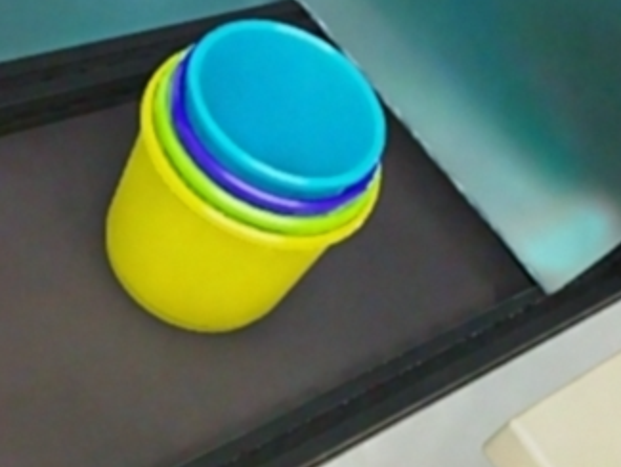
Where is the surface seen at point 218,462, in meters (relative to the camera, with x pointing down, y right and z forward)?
(0.072, -0.029, 0.418)

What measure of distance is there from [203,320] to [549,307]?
15.0 centimetres

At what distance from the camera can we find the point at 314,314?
49.5cm

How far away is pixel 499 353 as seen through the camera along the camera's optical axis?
0.494 meters

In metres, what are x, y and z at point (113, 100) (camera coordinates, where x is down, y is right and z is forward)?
(-0.051, -0.076, 0.506)

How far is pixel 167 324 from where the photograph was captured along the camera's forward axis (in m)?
0.465

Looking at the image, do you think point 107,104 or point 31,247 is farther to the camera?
point 107,104

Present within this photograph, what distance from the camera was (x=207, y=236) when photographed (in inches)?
16.59

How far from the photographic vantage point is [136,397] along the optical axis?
0.444m

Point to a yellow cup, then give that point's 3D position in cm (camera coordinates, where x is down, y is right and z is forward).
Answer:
(174, 240), at (0.2, -4.4, 43.0)

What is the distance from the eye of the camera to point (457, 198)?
22.21 inches

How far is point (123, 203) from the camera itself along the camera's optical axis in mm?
451

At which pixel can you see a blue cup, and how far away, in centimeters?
[285, 134], 47.1 centimeters

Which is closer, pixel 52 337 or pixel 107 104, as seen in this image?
pixel 52 337

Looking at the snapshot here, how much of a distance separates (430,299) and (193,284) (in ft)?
0.392

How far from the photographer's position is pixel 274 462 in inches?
16.78

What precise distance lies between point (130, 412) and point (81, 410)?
0.017m

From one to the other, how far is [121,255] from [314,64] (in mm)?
94

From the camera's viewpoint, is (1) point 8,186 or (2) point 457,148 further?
(2) point 457,148
